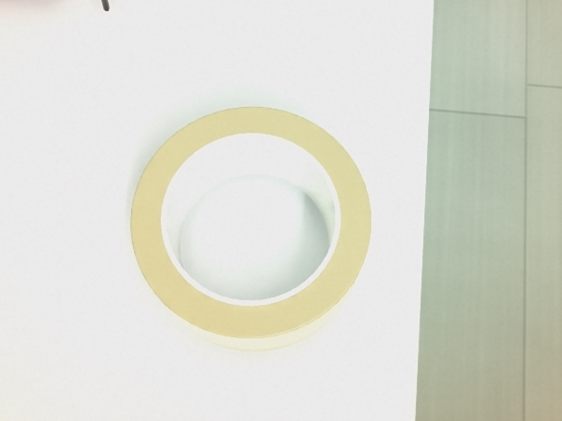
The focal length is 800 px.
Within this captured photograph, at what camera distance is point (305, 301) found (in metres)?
0.33

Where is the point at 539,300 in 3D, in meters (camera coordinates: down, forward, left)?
(0.127, 1.121, -0.362)

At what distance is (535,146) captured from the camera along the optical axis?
118.6cm

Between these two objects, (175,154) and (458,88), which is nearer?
(175,154)

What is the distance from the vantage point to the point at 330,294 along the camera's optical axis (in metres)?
0.33

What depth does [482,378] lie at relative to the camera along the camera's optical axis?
1091 mm

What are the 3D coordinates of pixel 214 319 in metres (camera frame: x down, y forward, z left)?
(0.045, 0.331, 0.028)

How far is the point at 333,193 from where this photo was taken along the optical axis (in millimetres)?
346

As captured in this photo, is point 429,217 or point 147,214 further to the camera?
point 429,217

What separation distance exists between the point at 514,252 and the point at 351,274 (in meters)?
0.86

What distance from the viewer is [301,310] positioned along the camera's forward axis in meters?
0.33

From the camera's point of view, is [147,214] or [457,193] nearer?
[147,214]

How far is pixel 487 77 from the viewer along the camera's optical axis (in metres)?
1.22

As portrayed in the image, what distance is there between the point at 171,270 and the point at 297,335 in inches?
2.48

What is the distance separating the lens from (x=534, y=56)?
1228 millimetres

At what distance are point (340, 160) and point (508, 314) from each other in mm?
835

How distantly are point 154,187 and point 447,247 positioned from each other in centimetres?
85.0
